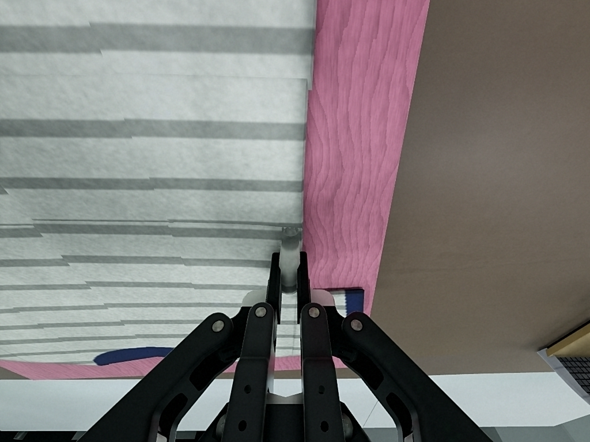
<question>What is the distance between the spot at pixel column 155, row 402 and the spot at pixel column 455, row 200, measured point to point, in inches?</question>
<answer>11.2 inches</answer>
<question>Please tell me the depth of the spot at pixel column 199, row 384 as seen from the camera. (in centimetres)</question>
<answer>9.5 centimetres</answer>
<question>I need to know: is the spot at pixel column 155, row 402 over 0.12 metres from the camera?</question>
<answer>No</answer>
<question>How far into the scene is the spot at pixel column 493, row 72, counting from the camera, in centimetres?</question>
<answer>16.2 centimetres</answer>
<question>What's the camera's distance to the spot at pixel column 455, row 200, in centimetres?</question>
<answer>23.0 centimetres</answer>
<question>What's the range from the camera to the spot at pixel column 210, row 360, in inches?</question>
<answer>4.1 inches</answer>
